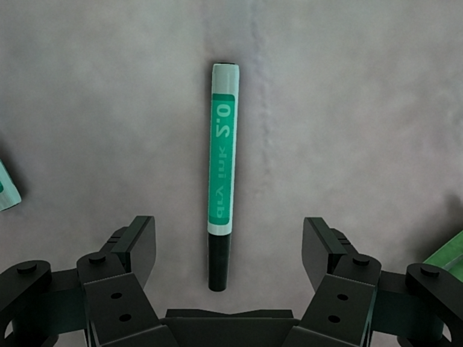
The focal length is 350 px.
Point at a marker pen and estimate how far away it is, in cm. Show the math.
Pixel: (221, 90)
Edge pixels: (219, 235), (226, 62)
Apparent span = sqrt((226 - 219)**2 + (235 - 62)**2) = 173 px
True span ~ 10.9 cm
Depth = focal length * true span / apparent span = 350 * 10.9 / 173 = 22.1 cm
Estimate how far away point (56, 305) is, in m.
0.101
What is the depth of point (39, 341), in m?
0.101
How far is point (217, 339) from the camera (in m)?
0.076
